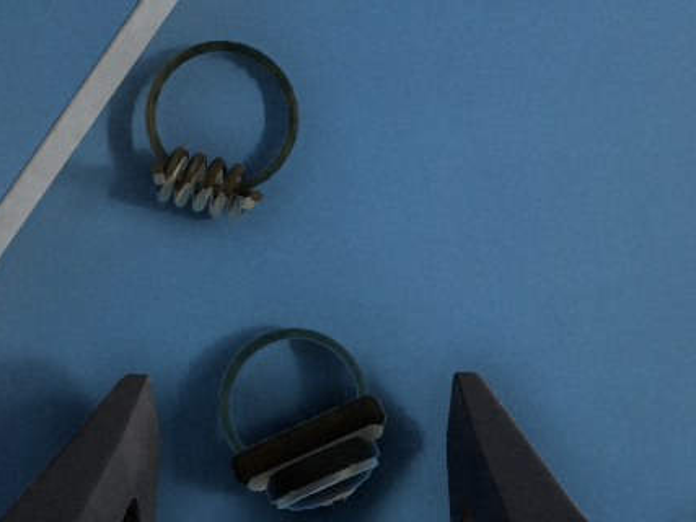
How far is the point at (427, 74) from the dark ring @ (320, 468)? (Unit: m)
Roughly 0.053 m.

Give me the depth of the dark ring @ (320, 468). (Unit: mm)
The camera is 121 mm from the dark ring @ (320, 468).

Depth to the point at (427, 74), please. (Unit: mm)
Roughly 131 mm.

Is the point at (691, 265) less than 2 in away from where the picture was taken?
no

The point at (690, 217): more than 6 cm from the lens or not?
yes

